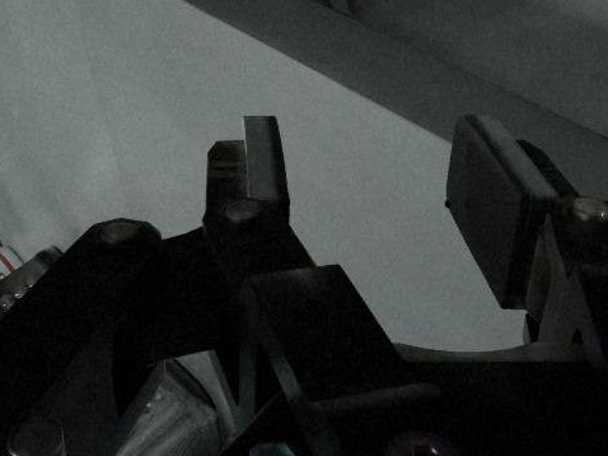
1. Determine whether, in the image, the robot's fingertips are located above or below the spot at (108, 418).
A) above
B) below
A
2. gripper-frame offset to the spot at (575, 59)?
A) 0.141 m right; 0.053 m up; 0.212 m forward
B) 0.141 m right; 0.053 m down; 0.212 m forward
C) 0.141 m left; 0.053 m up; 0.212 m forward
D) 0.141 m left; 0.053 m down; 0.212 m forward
B
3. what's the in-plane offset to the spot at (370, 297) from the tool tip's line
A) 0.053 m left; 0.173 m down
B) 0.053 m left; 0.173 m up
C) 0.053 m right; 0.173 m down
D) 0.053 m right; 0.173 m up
C
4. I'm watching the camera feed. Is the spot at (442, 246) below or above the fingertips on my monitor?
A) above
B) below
B
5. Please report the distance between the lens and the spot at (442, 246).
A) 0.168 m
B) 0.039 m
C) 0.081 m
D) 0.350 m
D
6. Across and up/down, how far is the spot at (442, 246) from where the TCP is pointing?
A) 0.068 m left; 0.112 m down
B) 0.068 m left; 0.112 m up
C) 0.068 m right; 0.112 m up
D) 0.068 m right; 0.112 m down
D
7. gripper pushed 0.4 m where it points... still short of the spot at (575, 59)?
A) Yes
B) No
B
